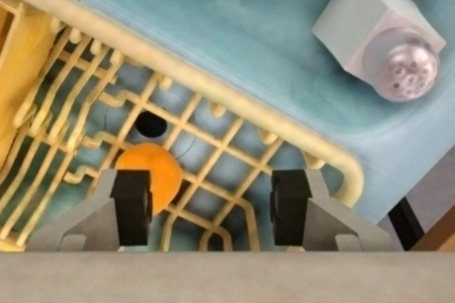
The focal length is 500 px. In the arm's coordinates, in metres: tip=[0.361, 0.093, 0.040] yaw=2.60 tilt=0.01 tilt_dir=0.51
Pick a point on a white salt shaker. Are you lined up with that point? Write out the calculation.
White salt shaker: at (363, 12)
Going straight down, the gripper lands at: (213, 71)
Gap right in the image ≈ 0.062 m
Gap up in the image ≈ 0.034 m
Image right, in the arm's axes = (cos(yaw), sin(yaw)) = (cos(2.60), sin(2.60)) = (-0.857, 0.516)
Image up, in the arm's axes = (-sin(yaw), cos(yaw)) = (-0.516, -0.857)
Move = gap right × image right + gap up × image up = 0.062 × (-0.857, 0.516) + 0.034 × (-0.516, -0.857) = (-0.071, 0.003) m
Goal = tip + move = (0.361, 0.093) + (-0.071, 0.003) = (0.290, 0.096) m
Distance to move = √((-0.071)² + 0.003²) = 0.071 m
Lined up (within 0.02 m)? 0.071 ≥ 0.02, so no
